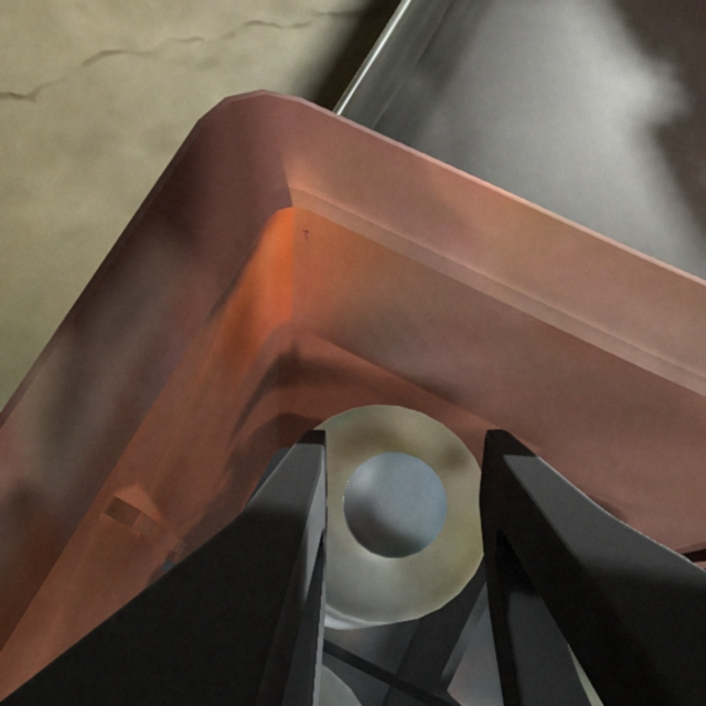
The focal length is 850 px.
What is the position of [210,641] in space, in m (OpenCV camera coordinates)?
(-0.011, 0.022, 0.065)

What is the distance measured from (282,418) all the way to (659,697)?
14.6 cm

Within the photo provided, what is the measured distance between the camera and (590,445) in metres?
0.133

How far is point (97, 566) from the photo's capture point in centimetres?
11.3

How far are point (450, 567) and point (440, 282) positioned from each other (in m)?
0.044

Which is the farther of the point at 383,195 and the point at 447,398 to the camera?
the point at 447,398

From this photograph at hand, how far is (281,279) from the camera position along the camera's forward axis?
131 millimetres

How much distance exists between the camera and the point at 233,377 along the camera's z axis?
0.446 feet

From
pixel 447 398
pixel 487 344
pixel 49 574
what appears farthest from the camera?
pixel 447 398

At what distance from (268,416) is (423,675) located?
0.064 m

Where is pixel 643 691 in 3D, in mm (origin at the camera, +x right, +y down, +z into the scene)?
(22, 25, 63)

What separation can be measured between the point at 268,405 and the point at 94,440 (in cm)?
8.3

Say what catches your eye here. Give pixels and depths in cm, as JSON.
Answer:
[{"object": "round cap", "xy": [400, 488], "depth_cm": 12.8}]

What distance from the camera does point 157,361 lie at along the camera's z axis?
10.3 cm

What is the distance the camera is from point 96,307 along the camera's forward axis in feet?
0.344

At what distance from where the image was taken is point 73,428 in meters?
0.099

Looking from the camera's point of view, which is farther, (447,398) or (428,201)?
(447,398)

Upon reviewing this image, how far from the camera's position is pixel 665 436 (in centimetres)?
11.9
